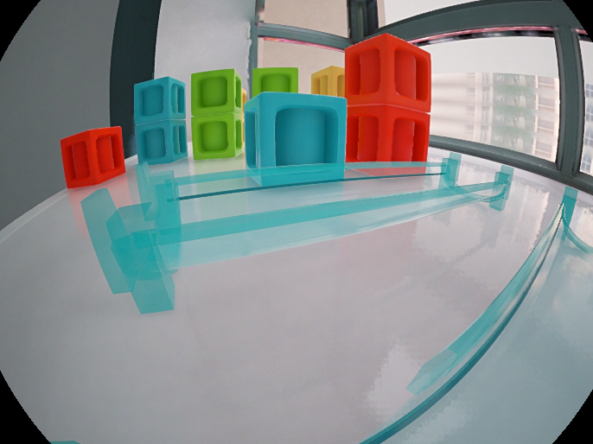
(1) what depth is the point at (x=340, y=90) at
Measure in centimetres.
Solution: It's 19.4 centimeters away.
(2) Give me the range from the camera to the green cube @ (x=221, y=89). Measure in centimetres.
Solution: Estimated at 19.1 centimeters.
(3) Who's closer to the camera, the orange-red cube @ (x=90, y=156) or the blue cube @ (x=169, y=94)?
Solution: Should be the orange-red cube.
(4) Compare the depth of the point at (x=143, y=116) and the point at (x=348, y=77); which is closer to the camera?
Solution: The point at (x=348, y=77) is closer.
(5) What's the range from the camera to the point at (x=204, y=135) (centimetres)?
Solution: I'd say 20.8 centimeters.
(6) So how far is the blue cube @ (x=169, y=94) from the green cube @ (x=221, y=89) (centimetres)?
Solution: Somewhere around 5.2 centimeters.
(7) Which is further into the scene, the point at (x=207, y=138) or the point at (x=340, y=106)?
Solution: The point at (x=207, y=138) is deeper.
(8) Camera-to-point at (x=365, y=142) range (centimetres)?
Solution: Roughly 13.9 centimeters from the viewpoint.
